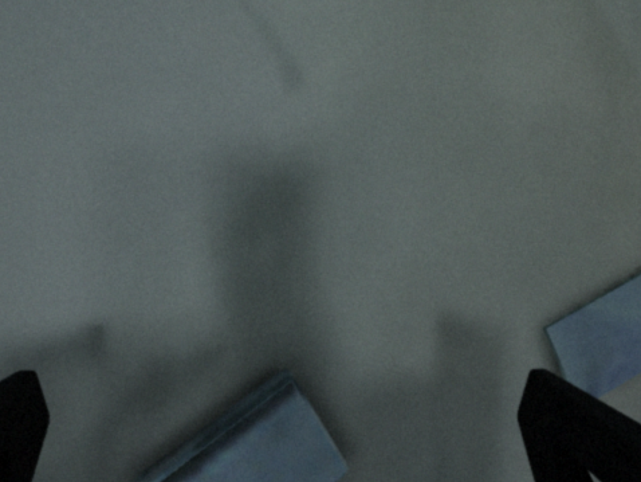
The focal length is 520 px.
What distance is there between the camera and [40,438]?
0.103 metres

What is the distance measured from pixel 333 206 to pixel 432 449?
0.091m

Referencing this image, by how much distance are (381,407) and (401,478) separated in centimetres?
2.7

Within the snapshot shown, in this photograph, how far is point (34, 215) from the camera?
14.0 cm

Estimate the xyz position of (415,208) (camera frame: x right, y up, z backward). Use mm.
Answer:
(30, 10, -169)

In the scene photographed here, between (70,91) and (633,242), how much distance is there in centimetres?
19.3

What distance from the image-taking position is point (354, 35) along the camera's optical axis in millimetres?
158

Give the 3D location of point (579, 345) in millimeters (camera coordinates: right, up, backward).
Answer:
(91, -37, -185)

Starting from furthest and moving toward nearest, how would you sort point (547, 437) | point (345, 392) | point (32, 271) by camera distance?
point (345, 392) > point (32, 271) > point (547, 437)

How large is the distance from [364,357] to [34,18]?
13.6 centimetres

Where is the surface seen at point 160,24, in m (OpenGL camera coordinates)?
(-0.044, 0.060, -0.143)

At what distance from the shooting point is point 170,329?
15.2 cm

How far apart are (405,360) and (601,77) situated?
0.386 feet

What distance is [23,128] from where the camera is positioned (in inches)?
5.40

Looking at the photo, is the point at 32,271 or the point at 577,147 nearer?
the point at 32,271

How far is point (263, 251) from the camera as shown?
6.19 inches

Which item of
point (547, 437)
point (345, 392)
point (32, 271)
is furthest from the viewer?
point (345, 392)

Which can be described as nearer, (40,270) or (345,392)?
(40,270)

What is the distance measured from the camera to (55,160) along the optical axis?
140mm

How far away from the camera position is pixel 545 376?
0.101 meters

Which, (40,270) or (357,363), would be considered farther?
(357,363)

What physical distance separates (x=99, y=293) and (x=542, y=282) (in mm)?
145

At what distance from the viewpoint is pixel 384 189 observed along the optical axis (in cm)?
16.5
